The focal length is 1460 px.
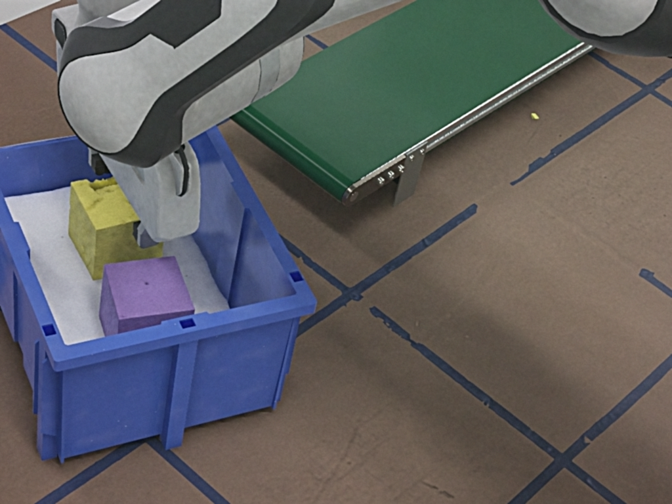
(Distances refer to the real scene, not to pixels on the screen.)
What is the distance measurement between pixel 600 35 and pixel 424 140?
0.68 m

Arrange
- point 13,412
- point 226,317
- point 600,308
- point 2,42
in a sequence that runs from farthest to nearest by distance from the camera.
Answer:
1. point 2,42
2. point 600,308
3. point 13,412
4. point 226,317

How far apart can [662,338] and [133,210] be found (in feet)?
1.60

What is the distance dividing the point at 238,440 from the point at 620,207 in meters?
0.49

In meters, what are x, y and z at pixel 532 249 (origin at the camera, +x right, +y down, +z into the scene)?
(0.185, -0.003, 1.368)

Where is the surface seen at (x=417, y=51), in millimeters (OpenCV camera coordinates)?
(80, -199, 1442)

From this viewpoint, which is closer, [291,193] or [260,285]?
[260,285]

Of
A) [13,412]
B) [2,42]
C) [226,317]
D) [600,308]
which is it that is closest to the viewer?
[226,317]

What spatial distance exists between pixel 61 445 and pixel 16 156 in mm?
293

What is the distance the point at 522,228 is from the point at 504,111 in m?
0.17

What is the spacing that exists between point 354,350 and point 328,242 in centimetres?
13.1

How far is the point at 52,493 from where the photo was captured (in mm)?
1090

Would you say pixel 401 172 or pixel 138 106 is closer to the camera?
pixel 138 106

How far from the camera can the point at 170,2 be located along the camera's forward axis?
2.816 feet

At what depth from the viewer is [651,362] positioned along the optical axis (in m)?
1.29

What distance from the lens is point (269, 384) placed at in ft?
3.76

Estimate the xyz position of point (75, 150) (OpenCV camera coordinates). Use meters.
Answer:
(-0.228, -0.089, 1.278)

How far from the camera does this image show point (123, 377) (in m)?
1.06

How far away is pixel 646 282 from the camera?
53.57 inches

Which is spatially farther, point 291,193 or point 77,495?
point 291,193

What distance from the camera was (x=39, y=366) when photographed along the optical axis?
1.05 metres

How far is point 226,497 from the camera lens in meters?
1.11

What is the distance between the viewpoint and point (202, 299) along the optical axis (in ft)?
3.96
